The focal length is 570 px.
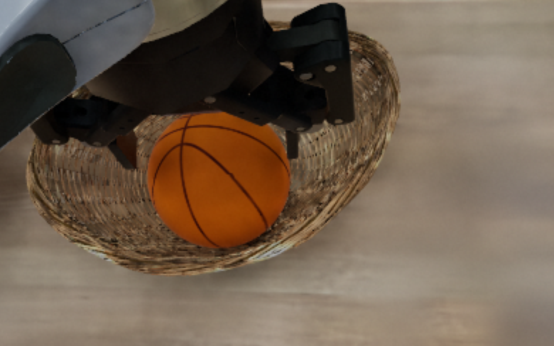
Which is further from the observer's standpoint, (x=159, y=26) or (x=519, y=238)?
(x=519, y=238)

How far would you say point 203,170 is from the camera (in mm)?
316

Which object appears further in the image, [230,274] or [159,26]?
[230,274]

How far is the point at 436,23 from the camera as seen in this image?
44.7 centimetres

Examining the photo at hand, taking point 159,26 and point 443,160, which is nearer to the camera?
point 159,26

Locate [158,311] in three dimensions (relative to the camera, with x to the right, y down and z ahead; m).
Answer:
(-0.079, 0.092, 0.379)

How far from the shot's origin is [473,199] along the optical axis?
0.396 metres

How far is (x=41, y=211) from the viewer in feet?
1.095

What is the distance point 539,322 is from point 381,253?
0.106 m

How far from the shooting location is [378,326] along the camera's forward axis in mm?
369

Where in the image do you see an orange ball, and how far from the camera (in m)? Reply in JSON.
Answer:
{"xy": [249, 179], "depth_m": 0.321}

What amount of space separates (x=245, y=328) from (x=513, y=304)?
173 mm

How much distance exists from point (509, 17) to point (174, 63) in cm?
35.1

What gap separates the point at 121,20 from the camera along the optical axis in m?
0.136

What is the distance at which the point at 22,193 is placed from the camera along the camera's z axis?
0.413 m

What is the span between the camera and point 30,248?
39.8 centimetres

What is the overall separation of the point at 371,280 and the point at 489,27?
217 mm

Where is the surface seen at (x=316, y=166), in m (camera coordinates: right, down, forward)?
(0.027, -0.004, 0.402)
